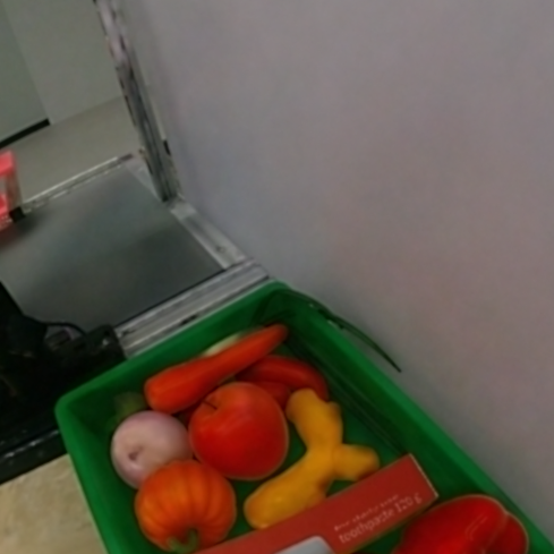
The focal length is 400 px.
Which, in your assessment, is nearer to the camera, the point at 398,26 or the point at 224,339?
the point at 398,26

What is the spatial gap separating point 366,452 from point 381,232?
171 millimetres

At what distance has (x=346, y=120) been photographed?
0.832 ft

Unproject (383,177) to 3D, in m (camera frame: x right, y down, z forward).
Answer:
(0.070, -0.064, 0.252)

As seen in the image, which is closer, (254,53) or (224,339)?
(254,53)

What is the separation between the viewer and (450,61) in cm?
16.6

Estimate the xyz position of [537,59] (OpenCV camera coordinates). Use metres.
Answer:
(0.112, -0.089, 0.128)

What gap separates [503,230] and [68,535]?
40.0cm

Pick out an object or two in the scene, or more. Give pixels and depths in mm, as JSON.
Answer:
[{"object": "red box", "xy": [333, 525], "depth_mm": 238}, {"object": "yellow vegetable", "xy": [308, 472], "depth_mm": 284}, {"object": "red bell pepper", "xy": [453, 553], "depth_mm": 178}, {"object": "orange-red vegetable", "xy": [228, 360], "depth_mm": 345}, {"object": "orange pumpkin", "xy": [192, 518], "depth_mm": 234}]

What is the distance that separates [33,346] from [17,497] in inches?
6.46

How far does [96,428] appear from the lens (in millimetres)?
340

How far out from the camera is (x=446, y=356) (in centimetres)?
27.3

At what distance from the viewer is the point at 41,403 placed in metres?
0.347

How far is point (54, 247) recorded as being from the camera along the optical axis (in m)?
0.591

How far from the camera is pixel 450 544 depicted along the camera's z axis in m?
0.185

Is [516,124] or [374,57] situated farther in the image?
[374,57]

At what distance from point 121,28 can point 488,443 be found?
62.0cm

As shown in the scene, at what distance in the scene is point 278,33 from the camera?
25.7cm
